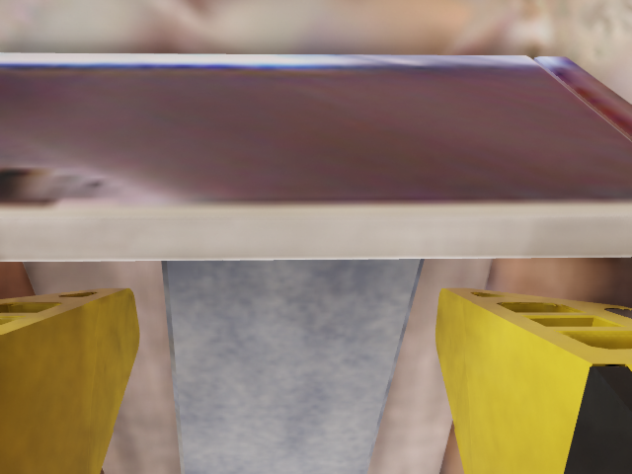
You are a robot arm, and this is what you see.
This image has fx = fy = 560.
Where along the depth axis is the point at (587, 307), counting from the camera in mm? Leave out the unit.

94

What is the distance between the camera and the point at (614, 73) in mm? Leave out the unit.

130

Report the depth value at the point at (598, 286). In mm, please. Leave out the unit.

105

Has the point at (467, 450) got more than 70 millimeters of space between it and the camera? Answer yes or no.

yes

